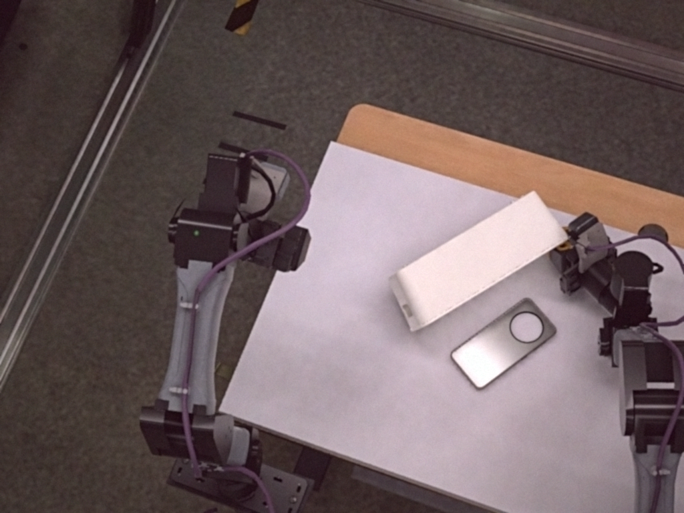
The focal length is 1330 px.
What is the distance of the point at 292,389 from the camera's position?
6.776ft

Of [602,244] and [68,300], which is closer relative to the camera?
[602,244]

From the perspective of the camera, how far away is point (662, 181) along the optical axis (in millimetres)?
2847

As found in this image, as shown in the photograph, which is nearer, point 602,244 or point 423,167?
point 602,244

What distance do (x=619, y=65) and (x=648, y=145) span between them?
0.19 m

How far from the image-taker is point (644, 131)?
289.6 centimetres

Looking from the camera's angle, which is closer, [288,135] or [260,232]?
[260,232]

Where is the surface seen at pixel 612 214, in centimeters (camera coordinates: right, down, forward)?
(44.1, -6.8, 217.1)

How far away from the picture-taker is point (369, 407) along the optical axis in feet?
6.71

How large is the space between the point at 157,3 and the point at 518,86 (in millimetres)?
853

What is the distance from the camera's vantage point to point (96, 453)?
2.70 meters

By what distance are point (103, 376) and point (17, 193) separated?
484 mm

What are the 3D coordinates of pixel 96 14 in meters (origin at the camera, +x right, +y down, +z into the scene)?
(-0.576, -0.568, 3.119)

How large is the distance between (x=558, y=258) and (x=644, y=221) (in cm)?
19.4

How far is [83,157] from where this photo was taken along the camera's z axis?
2.93m

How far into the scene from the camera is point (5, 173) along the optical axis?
2.97 m

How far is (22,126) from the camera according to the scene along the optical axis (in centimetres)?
301.4
